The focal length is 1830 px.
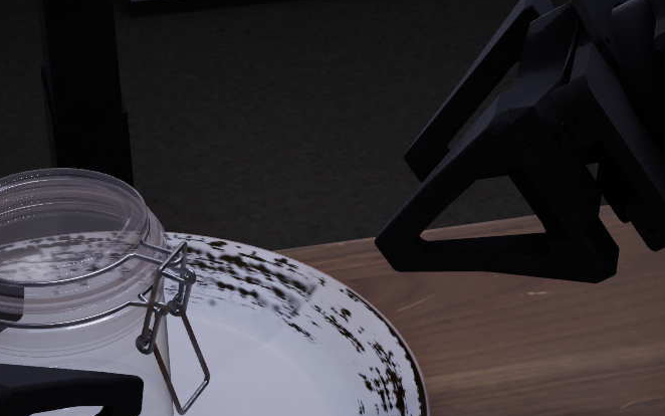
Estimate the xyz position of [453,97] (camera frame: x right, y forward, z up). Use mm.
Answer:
(43, 656, 39)

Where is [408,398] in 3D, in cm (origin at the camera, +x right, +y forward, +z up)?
(2.9, 71.0, -7.4)

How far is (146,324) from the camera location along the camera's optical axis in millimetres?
619

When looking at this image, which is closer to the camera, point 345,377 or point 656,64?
point 656,64

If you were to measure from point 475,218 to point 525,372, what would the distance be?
1.75 m

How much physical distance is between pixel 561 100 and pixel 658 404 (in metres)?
0.21

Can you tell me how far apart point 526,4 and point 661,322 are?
0.20 m

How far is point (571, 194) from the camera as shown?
574 mm

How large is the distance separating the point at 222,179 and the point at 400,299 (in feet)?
5.94

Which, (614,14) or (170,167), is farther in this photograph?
(170,167)

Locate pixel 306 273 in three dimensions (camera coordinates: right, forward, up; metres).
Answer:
(-0.011, 0.783, -0.028)

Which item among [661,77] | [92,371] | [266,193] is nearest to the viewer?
[661,77]

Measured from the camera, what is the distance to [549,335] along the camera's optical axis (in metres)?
0.77

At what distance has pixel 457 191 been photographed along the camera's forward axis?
23.39 inches

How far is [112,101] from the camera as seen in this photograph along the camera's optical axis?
110.8 centimetres

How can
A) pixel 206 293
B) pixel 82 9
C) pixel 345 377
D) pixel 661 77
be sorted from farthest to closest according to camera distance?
pixel 82 9, pixel 206 293, pixel 345 377, pixel 661 77

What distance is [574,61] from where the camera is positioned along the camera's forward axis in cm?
57.1

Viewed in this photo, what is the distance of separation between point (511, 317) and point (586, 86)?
24.3cm

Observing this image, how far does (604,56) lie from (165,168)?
6.796 feet

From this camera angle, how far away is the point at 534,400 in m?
0.73

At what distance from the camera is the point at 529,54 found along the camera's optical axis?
59.8cm

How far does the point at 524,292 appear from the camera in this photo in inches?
31.42

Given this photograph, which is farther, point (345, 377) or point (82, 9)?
point (82, 9)
